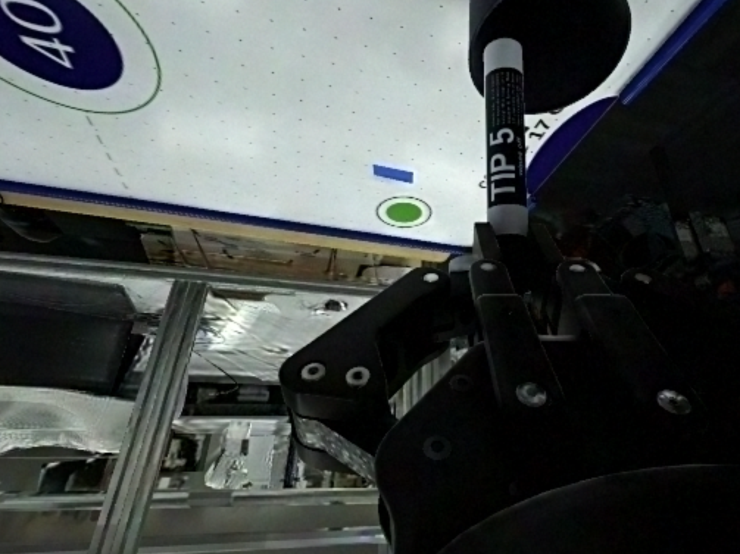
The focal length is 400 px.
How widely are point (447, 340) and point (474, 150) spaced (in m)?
0.363

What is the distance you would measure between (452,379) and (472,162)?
0.416m

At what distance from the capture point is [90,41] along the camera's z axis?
366 millimetres

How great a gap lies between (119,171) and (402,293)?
1.734 feet

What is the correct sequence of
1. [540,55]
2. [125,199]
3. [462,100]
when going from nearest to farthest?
[540,55]
[462,100]
[125,199]

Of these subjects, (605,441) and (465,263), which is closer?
(605,441)

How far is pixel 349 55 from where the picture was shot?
348mm

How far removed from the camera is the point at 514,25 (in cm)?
27.4

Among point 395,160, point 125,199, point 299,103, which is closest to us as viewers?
point 299,103

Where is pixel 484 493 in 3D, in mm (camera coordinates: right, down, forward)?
(19, 35, 66)

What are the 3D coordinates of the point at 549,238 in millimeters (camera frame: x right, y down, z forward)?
(69, -15, 145)

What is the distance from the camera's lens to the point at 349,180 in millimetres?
507

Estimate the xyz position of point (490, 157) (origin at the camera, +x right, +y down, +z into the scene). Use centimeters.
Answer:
(5.3, -5.2, 16.5)

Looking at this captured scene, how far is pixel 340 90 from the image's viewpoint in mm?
384

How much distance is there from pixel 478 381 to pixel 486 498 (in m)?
0.026

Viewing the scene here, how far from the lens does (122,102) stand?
1.394 ft

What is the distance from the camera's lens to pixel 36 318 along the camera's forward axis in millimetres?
1240

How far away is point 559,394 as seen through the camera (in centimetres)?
7.2

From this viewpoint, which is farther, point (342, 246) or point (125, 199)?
point (342, 246)

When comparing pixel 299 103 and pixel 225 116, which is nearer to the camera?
pixel 299 103

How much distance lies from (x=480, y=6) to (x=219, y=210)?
473mm

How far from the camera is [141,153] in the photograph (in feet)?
1.618

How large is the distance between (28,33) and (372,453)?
0.463 metres
